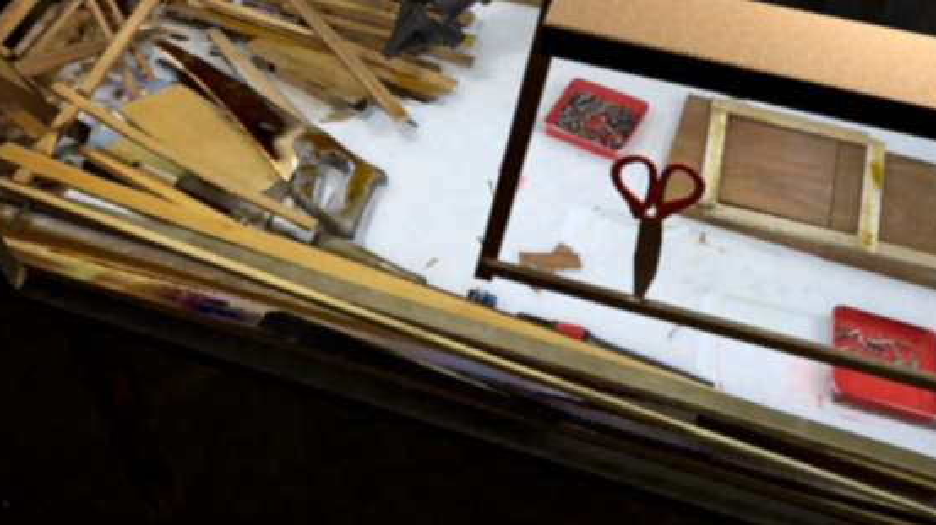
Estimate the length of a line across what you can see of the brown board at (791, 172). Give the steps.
Actual size ≈ 14.4 cm
Edges: (721, 157), (832, 182)
Apparent size = √((832 - 721)² + (182 - 157)²) = 114 px
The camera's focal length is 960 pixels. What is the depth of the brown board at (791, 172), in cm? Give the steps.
Distance = focal length × actual size / apparent size = 960 × 14.4 / 114 = 121.3 cm
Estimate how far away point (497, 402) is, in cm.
101.4
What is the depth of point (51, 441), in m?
1.793
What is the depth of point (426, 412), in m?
1.038
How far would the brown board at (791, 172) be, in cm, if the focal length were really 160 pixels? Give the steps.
Distance = focal length × actual size / apparent size = 160 × 14.4 / 114 = 20.2 cm
